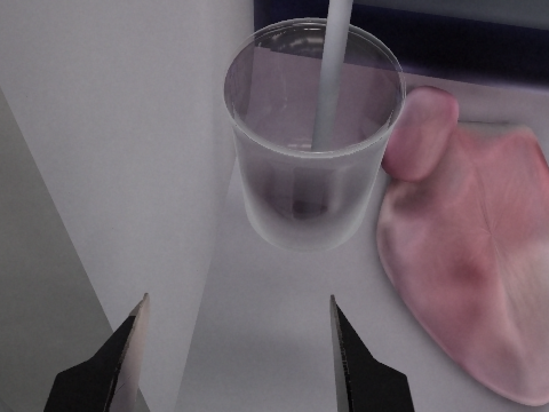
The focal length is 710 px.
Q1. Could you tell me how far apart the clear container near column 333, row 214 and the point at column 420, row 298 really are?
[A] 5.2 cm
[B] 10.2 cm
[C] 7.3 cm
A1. C

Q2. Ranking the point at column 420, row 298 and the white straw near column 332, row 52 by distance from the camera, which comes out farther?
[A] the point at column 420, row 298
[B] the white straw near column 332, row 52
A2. A

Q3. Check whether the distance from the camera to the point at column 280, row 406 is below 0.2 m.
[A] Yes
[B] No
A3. B

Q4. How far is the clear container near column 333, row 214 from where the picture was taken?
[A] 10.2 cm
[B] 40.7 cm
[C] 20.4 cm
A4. B

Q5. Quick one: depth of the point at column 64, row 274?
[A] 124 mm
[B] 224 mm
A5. B

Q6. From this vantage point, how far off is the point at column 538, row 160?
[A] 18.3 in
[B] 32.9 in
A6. A

